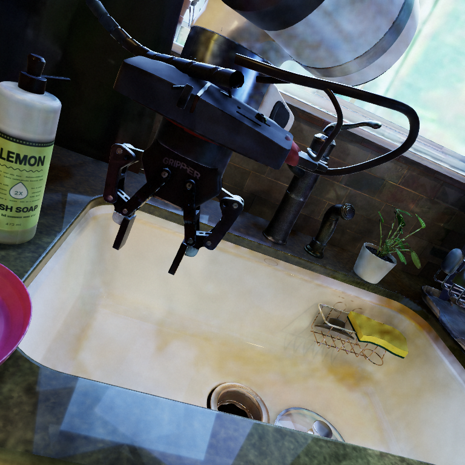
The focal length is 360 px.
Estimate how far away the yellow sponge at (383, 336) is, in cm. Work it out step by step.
Real span: about 11.8 cm
Endpoints: (350, 324), (407, 346)
Span in the image = sqrt((407 - 350)^2 + (346 - 324)^2) = 61 px
Distance = focal length * real span / span in the image = 360 * 11.8 / 61 = 69.6 cm
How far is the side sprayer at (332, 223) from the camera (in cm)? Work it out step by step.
Real span: about 13.6 cm
Endpoints: (309, 254), (347, 203)
Span in the image = sqrt((347 - 309)^2 + (254 - 203)^2) = 64 px
Distance = focal length * real span / span in the image = 360 * 13.6 / 64 = 76.5 cm
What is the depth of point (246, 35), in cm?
29.1
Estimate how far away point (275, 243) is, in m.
0.764
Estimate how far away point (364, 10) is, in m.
0.215
